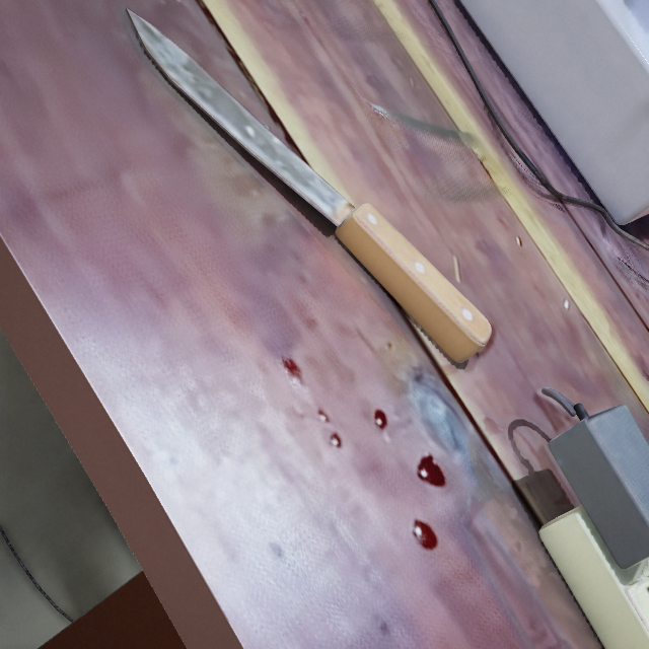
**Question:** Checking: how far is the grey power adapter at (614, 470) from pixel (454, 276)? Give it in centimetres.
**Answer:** 15.6 centimetres

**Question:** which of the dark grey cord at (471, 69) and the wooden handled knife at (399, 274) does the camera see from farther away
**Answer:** the dark grey cord

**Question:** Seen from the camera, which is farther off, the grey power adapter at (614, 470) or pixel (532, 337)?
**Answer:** pixel (532, 337)

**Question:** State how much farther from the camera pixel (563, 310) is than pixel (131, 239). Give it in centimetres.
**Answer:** 21.4 centimetres

